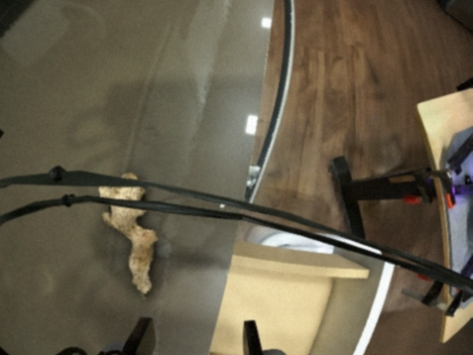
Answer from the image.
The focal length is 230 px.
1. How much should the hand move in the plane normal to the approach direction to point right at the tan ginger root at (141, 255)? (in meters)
Left: 0.054 meters, then up: 0.027 meters.
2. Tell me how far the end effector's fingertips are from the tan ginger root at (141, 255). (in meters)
0.088 meters.
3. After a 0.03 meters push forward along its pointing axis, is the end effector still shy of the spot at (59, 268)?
Yes.
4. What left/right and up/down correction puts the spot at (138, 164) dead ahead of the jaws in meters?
Left: 0.062 meters, then up: 0.107 meters.
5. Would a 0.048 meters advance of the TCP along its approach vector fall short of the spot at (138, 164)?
Yes.
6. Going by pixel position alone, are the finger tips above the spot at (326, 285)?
No.
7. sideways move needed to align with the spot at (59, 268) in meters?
Left: 0.162 meters.
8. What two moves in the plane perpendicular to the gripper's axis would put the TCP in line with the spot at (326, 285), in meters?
Right: 0.200 meters, then down: 0.094 meters.
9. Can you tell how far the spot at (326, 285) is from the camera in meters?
0.338 meters.
